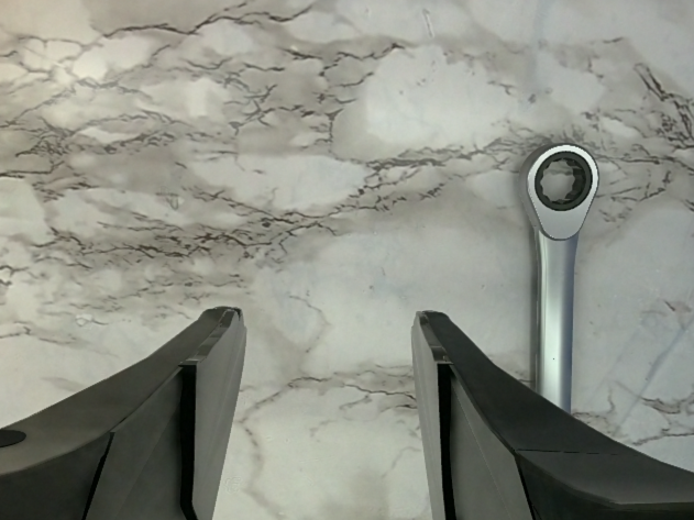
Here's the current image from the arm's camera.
Seen from the camera, the ratchet wrench @ (558, 250) lies at a depth of 24 cm.
The surface at (194, 422) appears at a camera distance of 10 cm.
The surface at (504, 185) sits 25 cm from the camera.
Seen from the camera, the surface at (8, 203) lies at a depth of 23 cm.
The surface at (352, 416) lies at roughly 26 cm from the camera.
Looking through the camera, the surface at (304, 144) is about 24 cm away.
The distance from the camera to the surface at (278, 134) is 24 cm.
